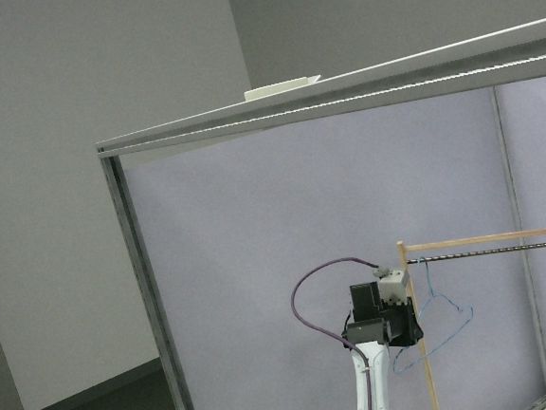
- Please report the distance between the lens and the wooden clothes rack @ (489, 237).
Options: 213 centimetres | 82 centimetres | 132 centimetres | 51 centimetres
- 132 centimetres
- The spot at (371, 141) or the spot at (156, 179), which one's closer?
Options: the spot at (371, 141) | the spot at (156, 179)
- the spot at (156, 179)
- distance camera the spot at (172, 283)
Options: 126 centimetres | 188 centimetres
- 126 centimetres
